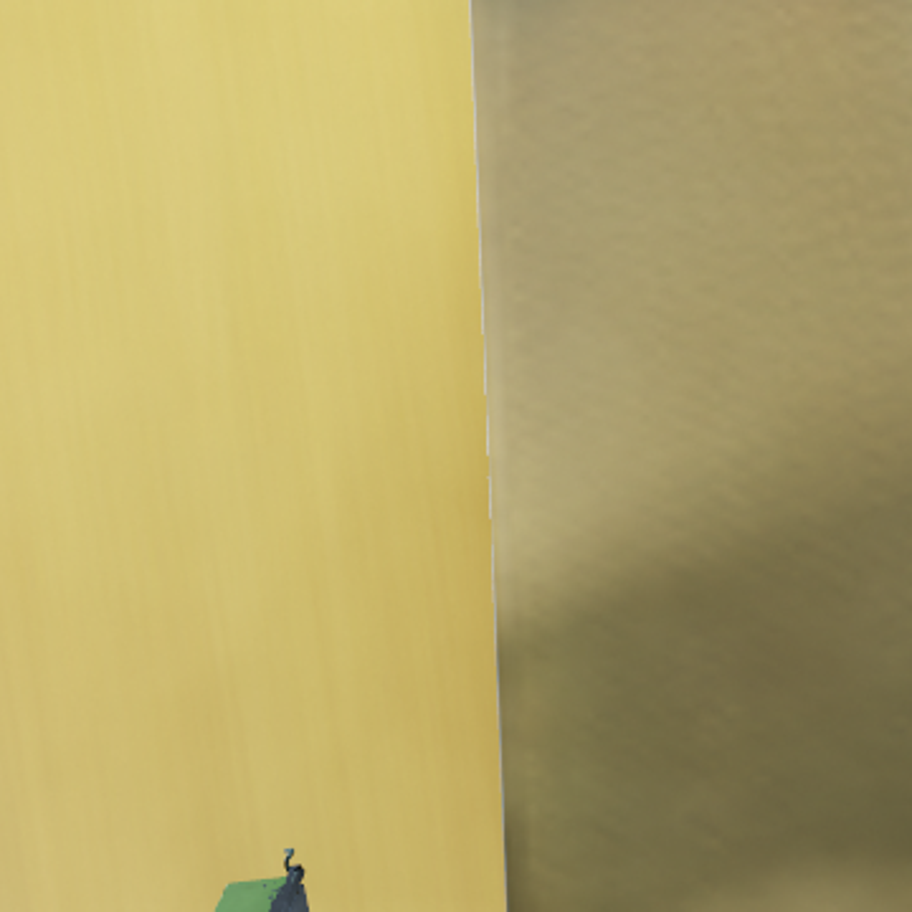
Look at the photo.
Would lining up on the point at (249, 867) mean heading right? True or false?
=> False
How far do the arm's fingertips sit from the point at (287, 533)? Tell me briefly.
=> 13.4 cm in a straight line.
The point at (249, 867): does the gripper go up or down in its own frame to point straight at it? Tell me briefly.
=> Shift down.
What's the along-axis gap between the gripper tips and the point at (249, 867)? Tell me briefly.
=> Approximately 8.7 cm.
